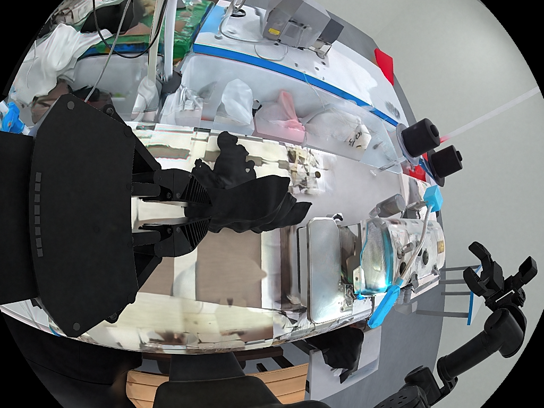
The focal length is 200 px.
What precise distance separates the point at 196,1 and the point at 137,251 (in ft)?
3.727

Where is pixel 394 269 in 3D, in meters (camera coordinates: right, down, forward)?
(0.194, 0.103, 0.266)

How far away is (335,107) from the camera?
2.760 ft

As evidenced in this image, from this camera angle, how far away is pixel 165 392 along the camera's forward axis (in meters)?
0.208

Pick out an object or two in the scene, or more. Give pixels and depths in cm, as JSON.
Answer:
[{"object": "sewing machine plate", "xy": [328, 275], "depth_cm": 37.9}, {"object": "black garment", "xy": [245, 198], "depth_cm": 19.6}]

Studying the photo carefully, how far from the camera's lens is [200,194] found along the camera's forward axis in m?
0.158

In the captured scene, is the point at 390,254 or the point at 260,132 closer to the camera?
the point at 390,254

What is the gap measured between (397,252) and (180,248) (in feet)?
1.008

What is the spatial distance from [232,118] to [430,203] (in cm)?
59.3

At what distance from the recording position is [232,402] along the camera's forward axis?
211 mm

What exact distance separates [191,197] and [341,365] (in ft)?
3.452

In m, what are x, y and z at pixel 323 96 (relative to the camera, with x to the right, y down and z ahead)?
(0.227, -0.477, 0.783)

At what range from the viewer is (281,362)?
742 mm

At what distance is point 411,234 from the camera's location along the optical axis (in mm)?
305

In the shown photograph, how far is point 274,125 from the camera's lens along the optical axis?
73.1 centimetres

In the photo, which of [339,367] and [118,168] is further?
[339,367]

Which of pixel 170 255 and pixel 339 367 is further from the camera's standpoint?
pixel 339 367

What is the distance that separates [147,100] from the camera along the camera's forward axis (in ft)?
1.508
